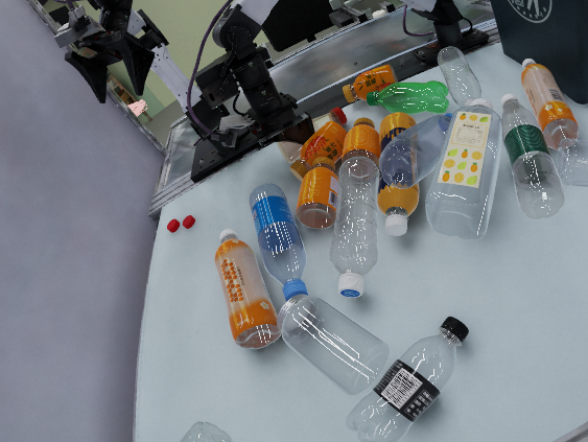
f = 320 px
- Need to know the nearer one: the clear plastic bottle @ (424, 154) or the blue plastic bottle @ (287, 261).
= clear plastic bottle
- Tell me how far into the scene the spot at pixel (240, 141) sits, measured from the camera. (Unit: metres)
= 0.772
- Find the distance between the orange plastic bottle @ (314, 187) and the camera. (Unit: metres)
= 0.479
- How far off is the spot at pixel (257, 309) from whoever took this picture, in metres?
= 0.402
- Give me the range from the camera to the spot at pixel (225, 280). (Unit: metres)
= 0.454
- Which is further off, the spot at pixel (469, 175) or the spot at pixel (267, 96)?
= spot at pixel (267, 96)
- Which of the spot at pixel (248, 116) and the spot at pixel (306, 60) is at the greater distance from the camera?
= spot at pixel (306, 60)
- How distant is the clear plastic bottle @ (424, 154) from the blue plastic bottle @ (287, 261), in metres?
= 0.227
